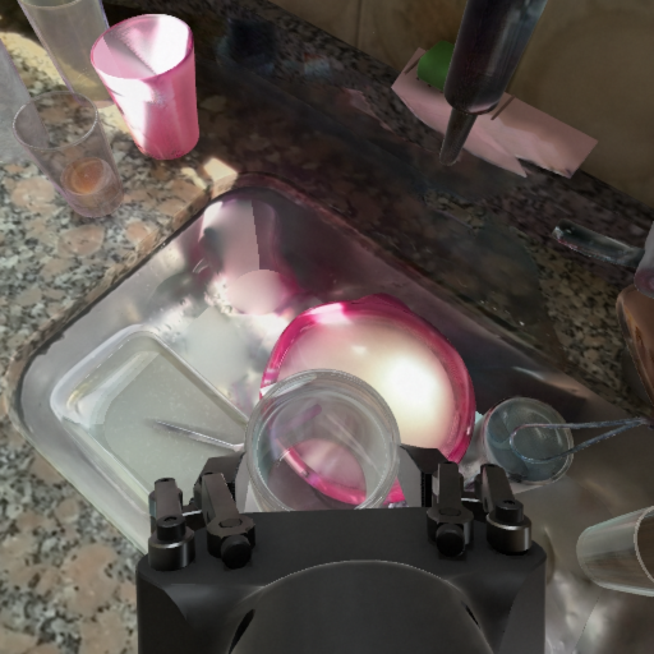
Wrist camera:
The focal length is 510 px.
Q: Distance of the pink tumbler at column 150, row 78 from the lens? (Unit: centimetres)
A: The pink tumbler at column 150, row 78 sits about 40.9cm away.
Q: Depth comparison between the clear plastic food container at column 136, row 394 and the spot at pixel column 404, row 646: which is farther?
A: The clear plastic food container at column 136, row 394, I'd say.
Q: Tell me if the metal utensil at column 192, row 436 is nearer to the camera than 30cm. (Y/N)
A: N.
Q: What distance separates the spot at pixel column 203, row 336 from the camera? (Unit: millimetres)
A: Close to 567mm.
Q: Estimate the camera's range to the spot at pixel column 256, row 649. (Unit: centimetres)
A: 7.7cm or so.
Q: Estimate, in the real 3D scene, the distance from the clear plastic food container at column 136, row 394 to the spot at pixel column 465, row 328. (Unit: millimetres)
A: Close to 341mm.
